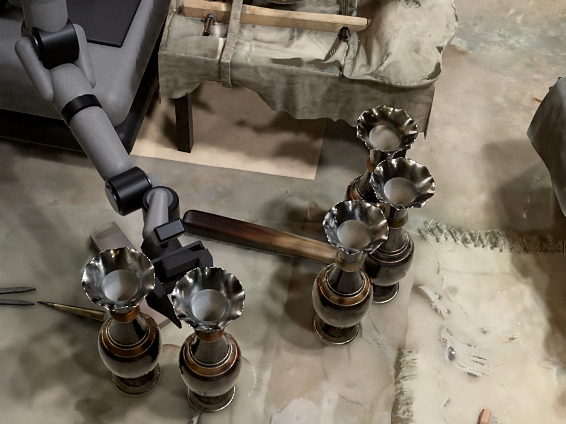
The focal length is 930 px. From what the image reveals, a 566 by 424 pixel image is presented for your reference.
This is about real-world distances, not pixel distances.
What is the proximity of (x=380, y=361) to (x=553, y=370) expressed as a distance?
290 mm

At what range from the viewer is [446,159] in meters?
1.83

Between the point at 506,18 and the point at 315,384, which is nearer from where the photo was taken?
the point at 315,384

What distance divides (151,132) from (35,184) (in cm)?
24.5

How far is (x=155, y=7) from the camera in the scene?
1784mm

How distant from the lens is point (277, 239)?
1657 millimetres

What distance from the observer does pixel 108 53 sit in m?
1.69

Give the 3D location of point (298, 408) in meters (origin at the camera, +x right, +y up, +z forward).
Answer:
(0.025, -0.319, 1.509)

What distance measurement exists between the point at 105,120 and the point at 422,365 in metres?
0.66

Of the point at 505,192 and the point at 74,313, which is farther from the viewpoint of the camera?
the point at 505,192

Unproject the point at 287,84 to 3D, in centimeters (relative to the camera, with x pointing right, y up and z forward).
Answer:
(0.8, 21.9, 160.4)

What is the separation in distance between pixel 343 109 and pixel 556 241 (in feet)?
1.55

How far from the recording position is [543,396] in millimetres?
1538

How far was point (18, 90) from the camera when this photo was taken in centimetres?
164.8

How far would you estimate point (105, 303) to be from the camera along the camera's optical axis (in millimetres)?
1262

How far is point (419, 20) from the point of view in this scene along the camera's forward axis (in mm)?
1560

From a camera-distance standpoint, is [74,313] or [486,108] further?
[486,108]

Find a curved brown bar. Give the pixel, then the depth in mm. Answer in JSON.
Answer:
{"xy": [208, 227], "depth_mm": 1662}
